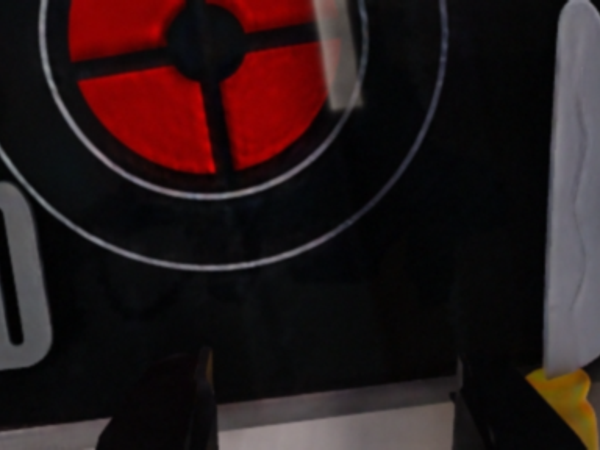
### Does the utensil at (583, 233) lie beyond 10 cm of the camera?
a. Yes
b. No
a.

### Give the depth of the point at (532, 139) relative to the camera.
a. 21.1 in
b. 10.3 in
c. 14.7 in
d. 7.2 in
d.

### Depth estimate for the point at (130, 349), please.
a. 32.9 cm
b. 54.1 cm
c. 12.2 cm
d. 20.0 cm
d.

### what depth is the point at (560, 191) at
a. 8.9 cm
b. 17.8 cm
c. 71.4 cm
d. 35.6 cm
b.

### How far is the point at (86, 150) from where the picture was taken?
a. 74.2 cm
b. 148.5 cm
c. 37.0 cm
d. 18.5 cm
d.

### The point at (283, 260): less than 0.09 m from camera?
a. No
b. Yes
a.

